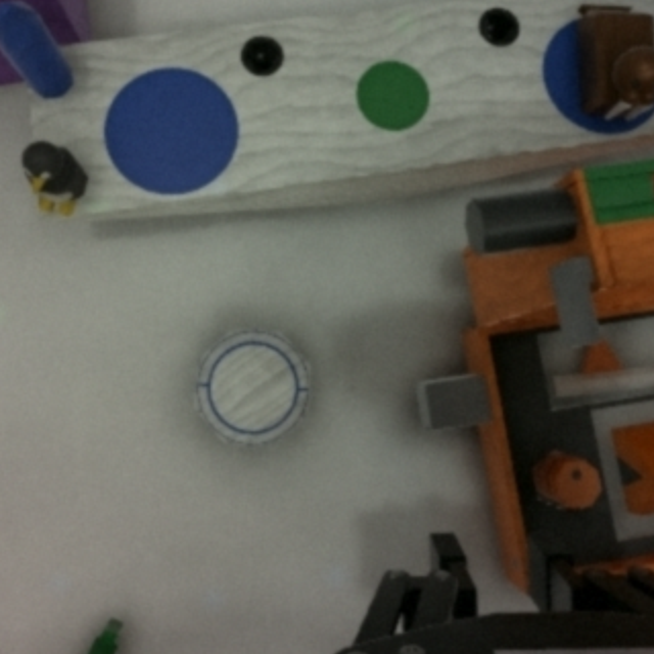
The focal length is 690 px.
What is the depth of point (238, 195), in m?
0.220
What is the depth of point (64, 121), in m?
0.217
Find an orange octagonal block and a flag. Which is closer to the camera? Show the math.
Orange octagonal block: at (567, 483), depth ≈ 22.6 cm
Flag: at (599, 360), depth ≈ 25.0 cm
Compare the depths: 22.6 < 25.0
Answer: orange octagonal block
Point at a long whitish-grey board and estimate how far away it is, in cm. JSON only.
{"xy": [307, 133], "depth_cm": 22.1}
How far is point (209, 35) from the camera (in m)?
0.225
